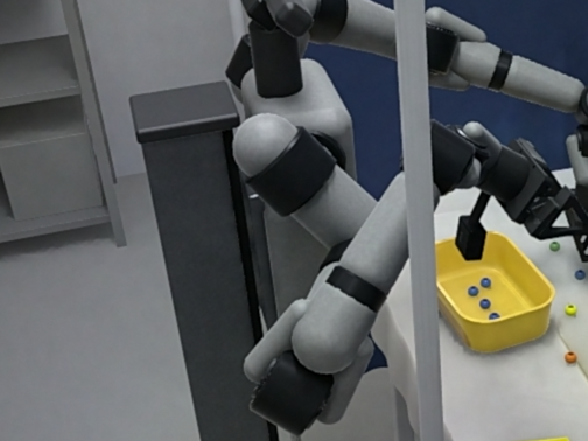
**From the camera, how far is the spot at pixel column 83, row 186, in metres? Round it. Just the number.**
3.5

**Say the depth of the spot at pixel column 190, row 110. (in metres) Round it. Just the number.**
1.4

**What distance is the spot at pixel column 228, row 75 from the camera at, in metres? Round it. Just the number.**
1.6

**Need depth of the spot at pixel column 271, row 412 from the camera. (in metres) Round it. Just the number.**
1.2

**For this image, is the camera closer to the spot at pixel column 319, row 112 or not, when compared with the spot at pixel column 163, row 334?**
yes

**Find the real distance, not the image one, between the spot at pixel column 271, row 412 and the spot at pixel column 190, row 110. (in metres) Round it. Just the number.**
0.4

